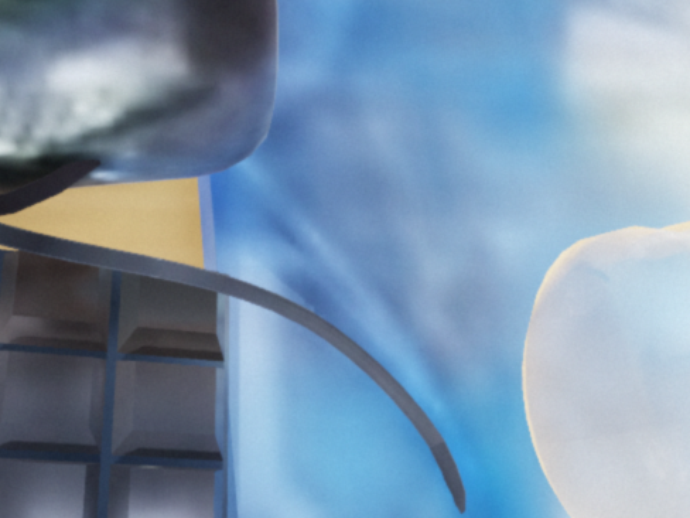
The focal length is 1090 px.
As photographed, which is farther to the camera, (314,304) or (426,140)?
(426,140)

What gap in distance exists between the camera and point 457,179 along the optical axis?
241 millimetres

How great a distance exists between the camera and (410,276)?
0.227m

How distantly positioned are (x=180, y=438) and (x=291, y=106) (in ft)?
0.282

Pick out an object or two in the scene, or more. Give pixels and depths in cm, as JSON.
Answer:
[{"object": "dark grey cable", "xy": [164, 272], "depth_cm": 18.1}]

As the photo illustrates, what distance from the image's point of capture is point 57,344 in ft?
0.611

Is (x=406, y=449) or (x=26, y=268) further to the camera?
(x=406, y=449)

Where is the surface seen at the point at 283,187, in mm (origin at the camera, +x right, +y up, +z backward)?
(-13, 15, -227)

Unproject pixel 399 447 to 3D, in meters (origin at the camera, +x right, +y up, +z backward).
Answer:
(0.010, -0.036, -0.210)

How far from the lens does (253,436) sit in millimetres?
202

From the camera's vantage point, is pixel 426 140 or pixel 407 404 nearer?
pixel 407 404

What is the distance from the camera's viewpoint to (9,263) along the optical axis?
0.188 meters

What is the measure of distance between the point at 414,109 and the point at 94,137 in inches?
3.41

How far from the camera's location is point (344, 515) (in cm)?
20.1

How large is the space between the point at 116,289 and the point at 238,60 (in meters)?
0.047

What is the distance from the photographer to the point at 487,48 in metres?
0.260

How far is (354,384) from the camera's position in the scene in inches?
8.37

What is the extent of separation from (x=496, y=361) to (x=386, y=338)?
0.024 m
